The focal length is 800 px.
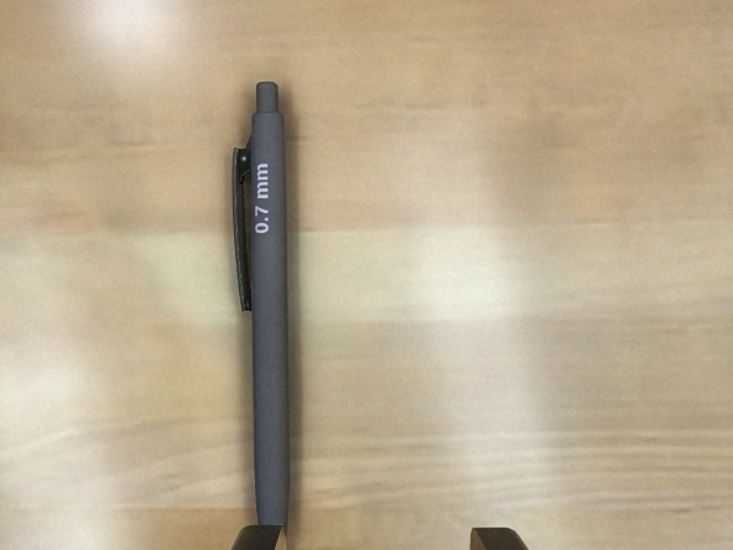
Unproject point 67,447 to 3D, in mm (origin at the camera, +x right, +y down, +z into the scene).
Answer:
(-87, 50, 231)

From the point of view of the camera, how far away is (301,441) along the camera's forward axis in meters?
0.227

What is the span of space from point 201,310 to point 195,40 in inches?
3.09

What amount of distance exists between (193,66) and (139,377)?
3.61 inches

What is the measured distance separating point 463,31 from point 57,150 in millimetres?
123

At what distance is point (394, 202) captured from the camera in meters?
0.228

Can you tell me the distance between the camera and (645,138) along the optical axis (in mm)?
225

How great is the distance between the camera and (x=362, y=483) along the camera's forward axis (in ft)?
0.740

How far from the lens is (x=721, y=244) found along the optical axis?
8.75 inches

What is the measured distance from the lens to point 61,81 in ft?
0.773

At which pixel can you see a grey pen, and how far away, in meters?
(274, 285), 0.219 meters

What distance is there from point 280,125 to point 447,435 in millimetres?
98

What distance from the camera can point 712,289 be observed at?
0.728ft

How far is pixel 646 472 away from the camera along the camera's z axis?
22.1 cm

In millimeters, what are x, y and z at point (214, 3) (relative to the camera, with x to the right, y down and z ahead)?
(-44, -79, 234)
